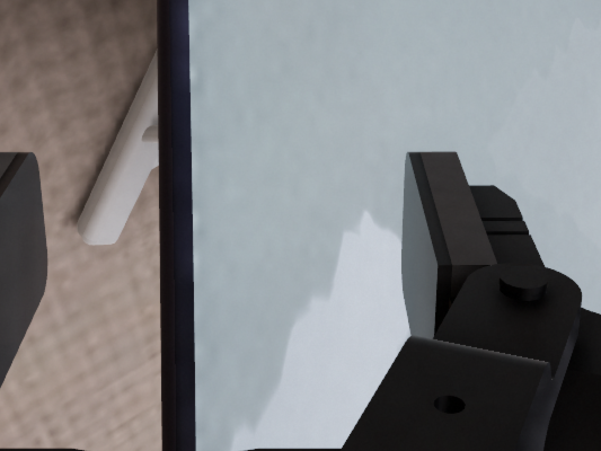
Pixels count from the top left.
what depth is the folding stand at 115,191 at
Its depth is about 0.330m.
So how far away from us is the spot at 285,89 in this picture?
About 0.204m.
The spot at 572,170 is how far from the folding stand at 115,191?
It's about 0.133m.
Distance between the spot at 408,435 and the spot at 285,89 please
It's about 0.124m.
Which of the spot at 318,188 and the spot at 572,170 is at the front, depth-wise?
The spot at 318,188 is closer.
